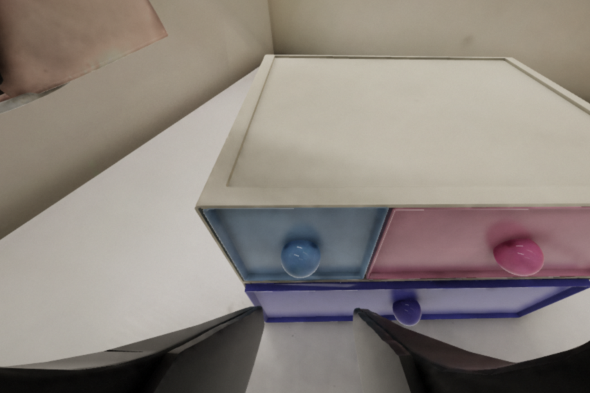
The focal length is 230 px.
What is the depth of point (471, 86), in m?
0.173
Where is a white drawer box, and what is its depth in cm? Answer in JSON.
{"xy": [469, 154], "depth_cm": 11.6}
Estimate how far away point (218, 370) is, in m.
0.062
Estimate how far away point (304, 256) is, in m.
0.110
